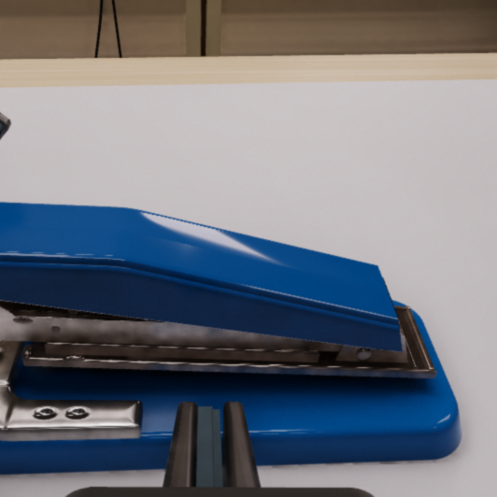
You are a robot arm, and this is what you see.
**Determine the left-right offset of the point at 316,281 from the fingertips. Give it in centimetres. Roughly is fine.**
3 centimeters right

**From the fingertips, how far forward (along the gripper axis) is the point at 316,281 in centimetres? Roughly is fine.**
3 centimeters

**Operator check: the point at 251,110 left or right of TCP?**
Right

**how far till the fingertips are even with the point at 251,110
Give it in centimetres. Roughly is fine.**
22 centimeters

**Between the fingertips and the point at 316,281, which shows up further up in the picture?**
The point at 316,281

